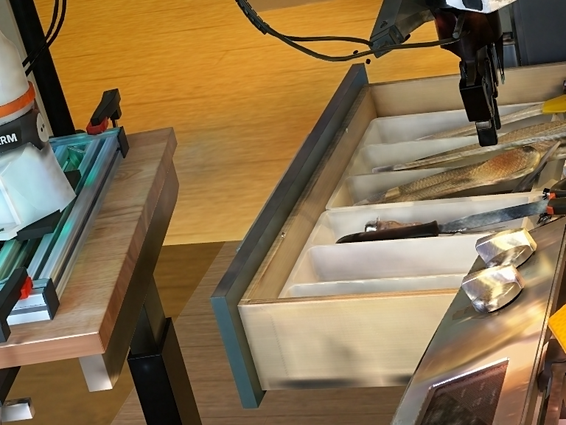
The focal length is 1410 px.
[request] Which is the more faraway one, the spot at pixel (562, 272) or the spot at pixel (54, 88)?
[reply] The spot at pixel (54, 88), I'd say.
[request] What depth would a depth sensor at the camera report for the tan wooden spoon at pixel (520, 164)?
[reply] Roughly 1.82m from the viewpoint.
[request] Say the depth of the range knob at pixel (499, 249).
[reply] That's 1.37m.
